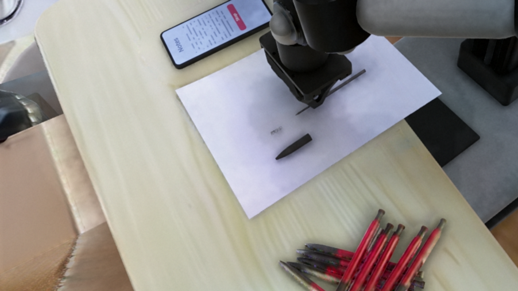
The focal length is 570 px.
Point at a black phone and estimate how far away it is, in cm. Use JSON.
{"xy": [200, 45], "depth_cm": 80.8}
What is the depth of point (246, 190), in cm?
70.3
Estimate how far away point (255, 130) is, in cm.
74.0
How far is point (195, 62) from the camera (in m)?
0.80
